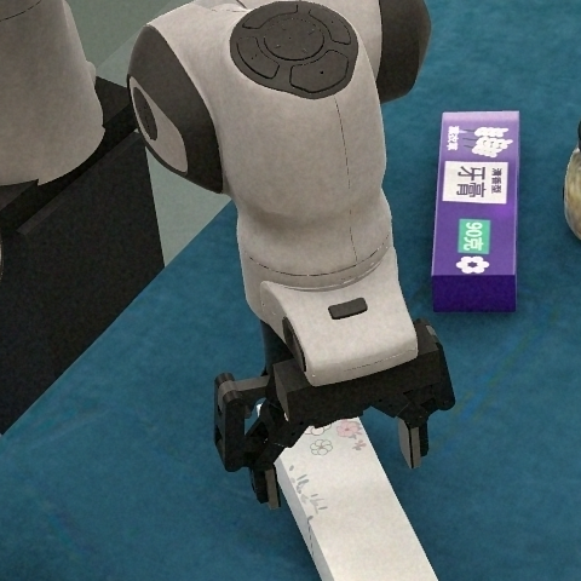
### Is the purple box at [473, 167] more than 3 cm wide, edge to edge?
Yes

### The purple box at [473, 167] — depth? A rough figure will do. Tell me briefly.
Looks like 174 cm.

